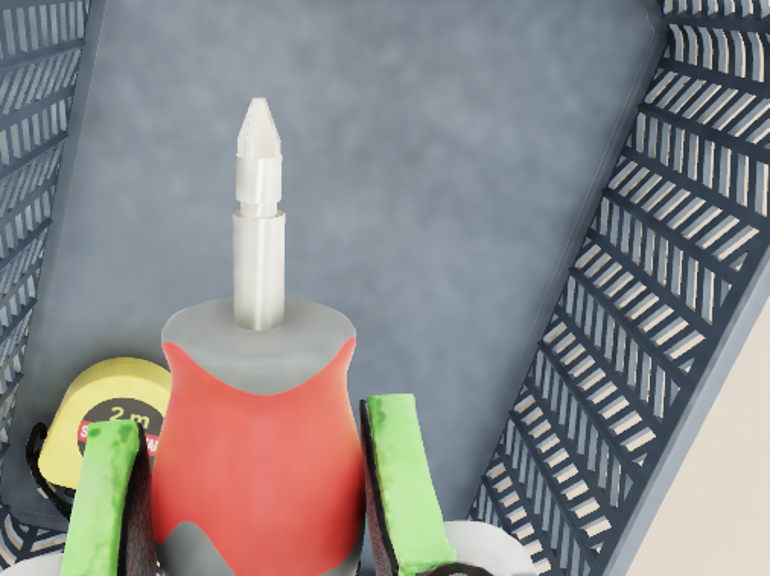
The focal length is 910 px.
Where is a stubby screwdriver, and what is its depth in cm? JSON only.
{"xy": [283, 519], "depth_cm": 12.7}
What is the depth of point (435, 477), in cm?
41.5
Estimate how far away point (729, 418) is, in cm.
41.4
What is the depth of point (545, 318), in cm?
38.4
